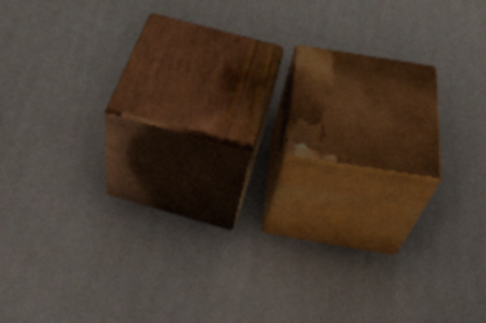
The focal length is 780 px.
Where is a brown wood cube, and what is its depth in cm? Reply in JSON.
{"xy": [184, 104], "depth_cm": 14.8}
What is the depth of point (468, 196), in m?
0.17
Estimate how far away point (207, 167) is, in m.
0.15
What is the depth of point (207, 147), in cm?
14.5
